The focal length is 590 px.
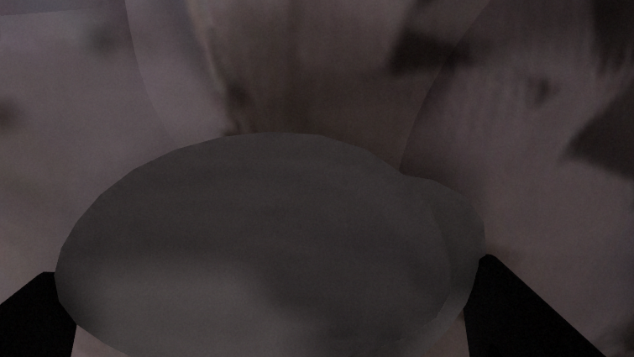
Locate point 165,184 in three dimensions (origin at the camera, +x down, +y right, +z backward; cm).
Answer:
(0.1, -2.3, -8.9)

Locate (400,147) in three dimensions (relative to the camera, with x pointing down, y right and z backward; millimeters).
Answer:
(-8, 21, -147)

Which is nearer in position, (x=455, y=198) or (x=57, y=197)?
(x=455, y=198)

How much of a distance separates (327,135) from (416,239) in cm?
5.7

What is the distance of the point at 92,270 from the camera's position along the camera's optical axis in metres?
0.096

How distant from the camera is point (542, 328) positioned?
0.079 m

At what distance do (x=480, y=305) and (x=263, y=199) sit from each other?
4.1cm

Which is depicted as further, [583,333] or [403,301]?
[583,333]

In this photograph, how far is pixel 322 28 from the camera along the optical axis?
134 mm

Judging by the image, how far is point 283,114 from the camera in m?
0.143

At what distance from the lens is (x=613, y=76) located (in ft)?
0.460

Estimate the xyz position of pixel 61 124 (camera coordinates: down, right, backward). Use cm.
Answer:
(-1.3, -6.4, -14.5)

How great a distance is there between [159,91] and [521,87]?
3.41 inches

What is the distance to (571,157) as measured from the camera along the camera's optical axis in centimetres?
14.9

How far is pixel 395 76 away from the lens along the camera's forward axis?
138 millimetres

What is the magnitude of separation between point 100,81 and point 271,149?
0.072 metres

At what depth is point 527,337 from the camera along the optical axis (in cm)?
8.0

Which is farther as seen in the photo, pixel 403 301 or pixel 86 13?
pixel 86 13

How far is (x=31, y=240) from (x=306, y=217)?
0.343 feet

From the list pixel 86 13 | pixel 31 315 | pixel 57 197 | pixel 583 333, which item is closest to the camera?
pixel 31 315

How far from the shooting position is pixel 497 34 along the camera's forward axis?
0.135 m

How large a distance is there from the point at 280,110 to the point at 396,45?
3.1 cm

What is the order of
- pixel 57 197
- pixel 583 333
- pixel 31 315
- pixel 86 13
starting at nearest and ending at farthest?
pixel 31 315 → pixel 86 13 → pixel 57 197 → pixel 583 333
